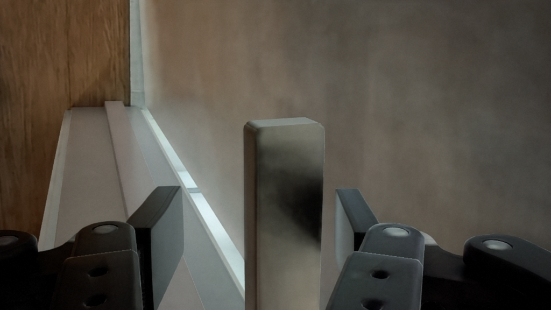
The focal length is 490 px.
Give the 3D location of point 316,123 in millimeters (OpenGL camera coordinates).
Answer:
(12, 9, -139)

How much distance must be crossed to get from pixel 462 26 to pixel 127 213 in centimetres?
38.2

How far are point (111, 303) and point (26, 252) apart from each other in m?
0.04

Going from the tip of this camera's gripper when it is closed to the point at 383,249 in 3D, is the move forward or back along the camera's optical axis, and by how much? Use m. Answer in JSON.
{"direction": "back", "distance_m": 0.058}

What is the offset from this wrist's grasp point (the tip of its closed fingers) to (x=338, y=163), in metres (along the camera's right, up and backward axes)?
(0.035, 0.016, -0.080)

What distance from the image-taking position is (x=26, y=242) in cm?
9.5

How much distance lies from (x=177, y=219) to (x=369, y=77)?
10.2cm

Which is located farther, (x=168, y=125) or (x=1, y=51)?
(x=1, y=51)

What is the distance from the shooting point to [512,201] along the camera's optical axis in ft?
0.44

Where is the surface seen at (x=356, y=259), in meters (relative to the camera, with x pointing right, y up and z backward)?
(0.013, -0.017, -0.078)

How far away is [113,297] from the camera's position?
2.57 inches

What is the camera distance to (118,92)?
102.5 cm

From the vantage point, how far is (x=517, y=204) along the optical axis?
13.3cm

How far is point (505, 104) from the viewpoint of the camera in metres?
0.13

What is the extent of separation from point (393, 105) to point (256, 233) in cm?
7.8

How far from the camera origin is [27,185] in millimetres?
1013

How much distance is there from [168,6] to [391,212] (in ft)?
1.77

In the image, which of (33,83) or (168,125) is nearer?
(168,125)

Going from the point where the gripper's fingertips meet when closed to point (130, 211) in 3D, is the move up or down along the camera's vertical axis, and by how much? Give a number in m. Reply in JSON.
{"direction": "down", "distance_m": 0.034}

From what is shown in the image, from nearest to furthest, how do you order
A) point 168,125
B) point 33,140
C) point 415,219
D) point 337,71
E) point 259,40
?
point 415,219
point 337,71
point 259,40
point 168,125
point 33,140

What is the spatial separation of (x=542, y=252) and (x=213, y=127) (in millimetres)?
390

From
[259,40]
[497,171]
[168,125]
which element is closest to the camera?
[497,171]

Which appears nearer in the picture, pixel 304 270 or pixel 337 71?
pixel 304 270

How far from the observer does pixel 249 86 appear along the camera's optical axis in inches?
13.78

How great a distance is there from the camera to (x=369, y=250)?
0.09 meters

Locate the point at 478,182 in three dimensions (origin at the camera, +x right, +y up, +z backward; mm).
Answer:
(60, -8, -146)

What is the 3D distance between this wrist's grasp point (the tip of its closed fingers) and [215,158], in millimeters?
323
